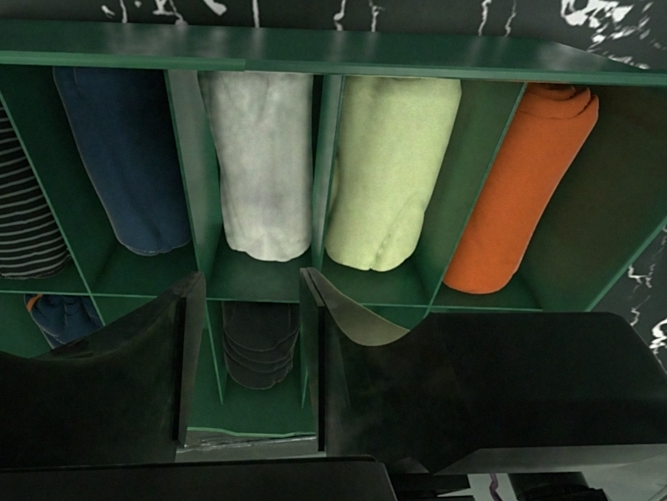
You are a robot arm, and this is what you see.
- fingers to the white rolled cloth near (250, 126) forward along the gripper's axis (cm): 5
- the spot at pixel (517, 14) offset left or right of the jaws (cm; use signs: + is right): 12
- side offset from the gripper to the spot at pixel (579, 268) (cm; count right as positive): 15
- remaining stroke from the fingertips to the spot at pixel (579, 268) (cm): 1
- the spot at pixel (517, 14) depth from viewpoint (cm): 17
